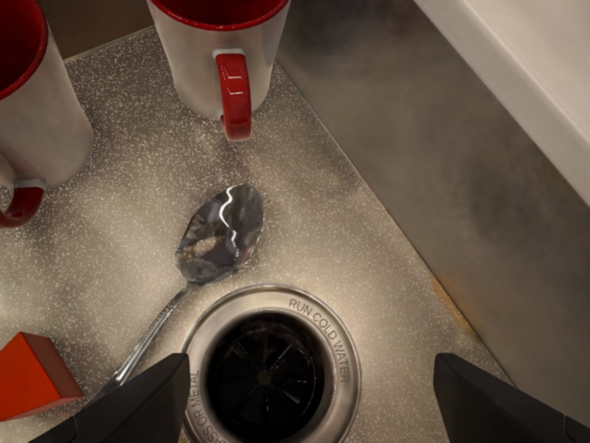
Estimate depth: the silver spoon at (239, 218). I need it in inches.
Approximately 12.3 in
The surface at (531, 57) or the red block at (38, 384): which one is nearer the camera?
The surface at (531, 57)
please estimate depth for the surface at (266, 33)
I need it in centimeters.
Approximately 25.1 cm
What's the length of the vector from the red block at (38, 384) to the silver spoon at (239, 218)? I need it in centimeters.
Approximately 15.4 cm
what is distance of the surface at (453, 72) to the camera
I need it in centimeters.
Approximately 21.1 cm
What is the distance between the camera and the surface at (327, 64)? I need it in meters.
Approximately 0.301 m
